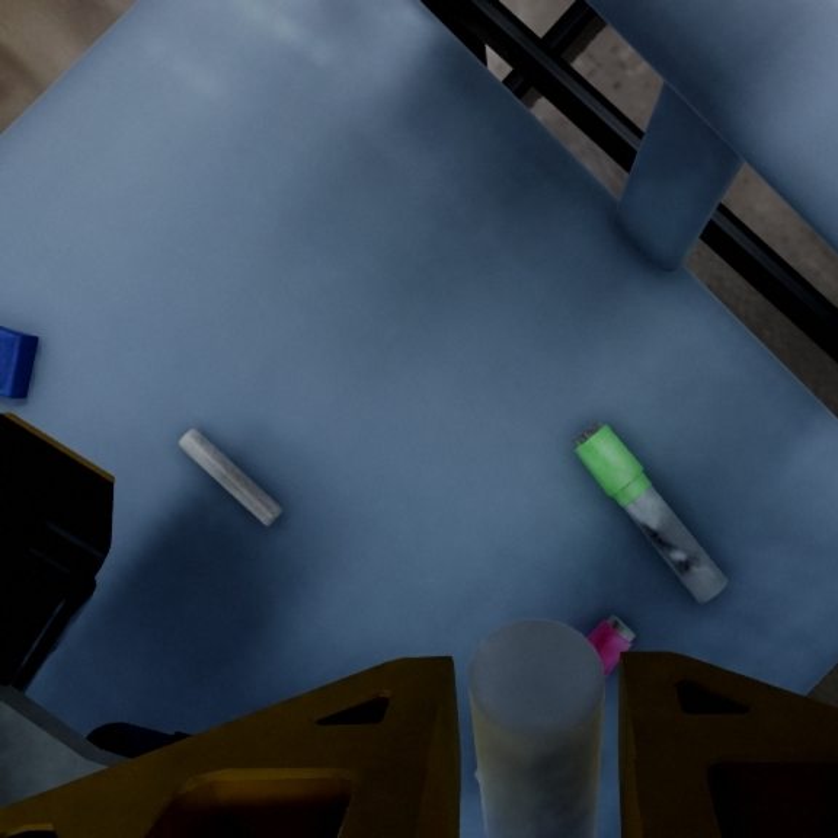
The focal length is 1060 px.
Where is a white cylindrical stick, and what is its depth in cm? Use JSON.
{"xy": [539, 713], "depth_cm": 7.7}
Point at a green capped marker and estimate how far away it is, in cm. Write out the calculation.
Position in the image: (680, 553)
Endpoints: (638, 497), (716, 594)
Apparent span = sqrt((716 - 638)**2 + (594 - 497)**2) = 124 px
True span ~ 5.7 cm
Distance from the camera = focal length * true span / apparent span = 1060 * 5.7 / 124 = 48.7 cm
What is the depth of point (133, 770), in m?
0.066
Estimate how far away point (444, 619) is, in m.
0.496
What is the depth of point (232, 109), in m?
0.494
